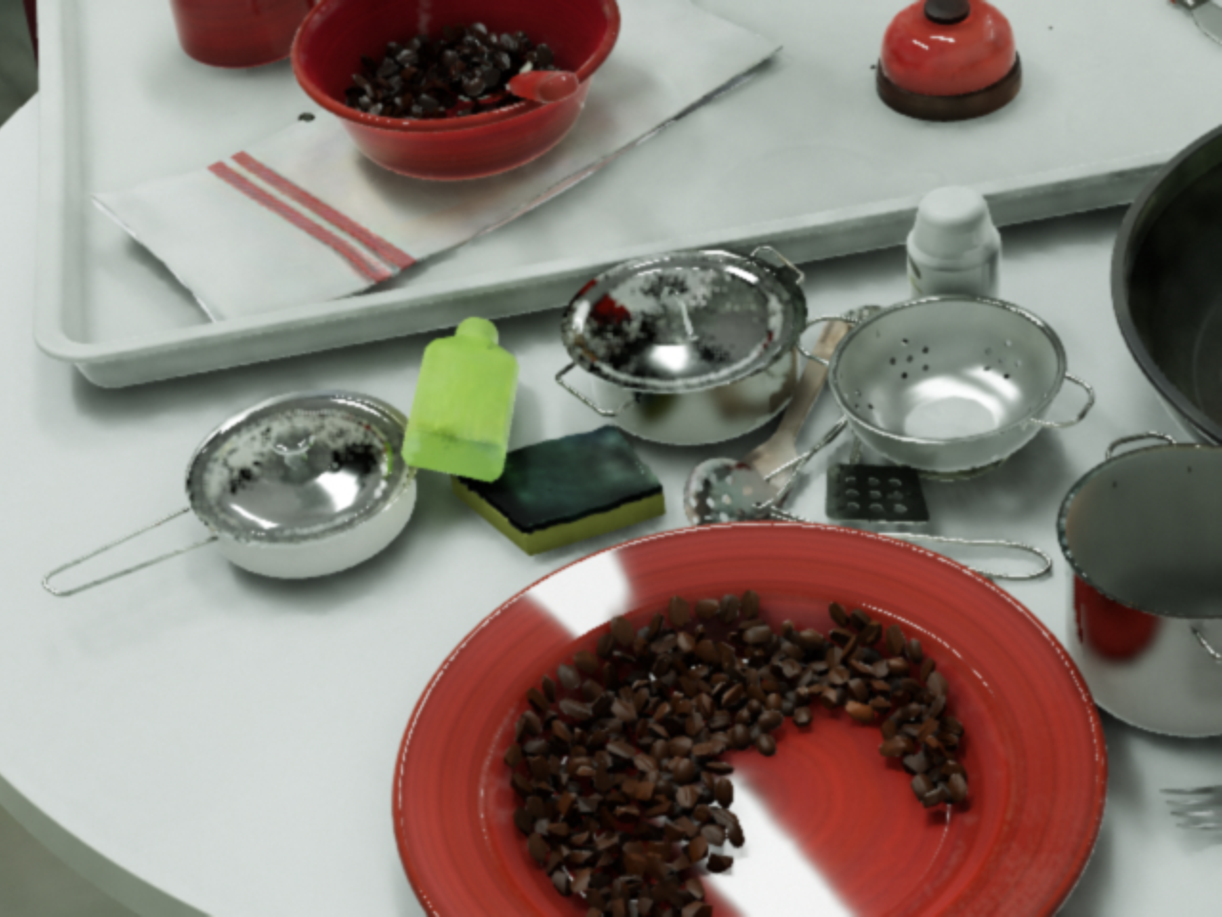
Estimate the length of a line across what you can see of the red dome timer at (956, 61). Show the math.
Actual size: about 7.0 cm
Edge pixels: (878, 61), (1021, 61)
Size in the image = 1021 - 878 = 143 px
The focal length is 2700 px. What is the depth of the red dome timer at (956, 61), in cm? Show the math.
Distance = focal length * actual size / size in the image = 2700 * 7.0 / 143 = 132.2 cm
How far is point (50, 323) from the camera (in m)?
1.229
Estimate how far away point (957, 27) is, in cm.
130.3
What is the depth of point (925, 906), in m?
0.941
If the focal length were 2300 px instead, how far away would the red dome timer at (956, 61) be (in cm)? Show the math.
Distance = focal length * actual size / size in the image = 2300 * 7.0 / 143 = 112.6 cm
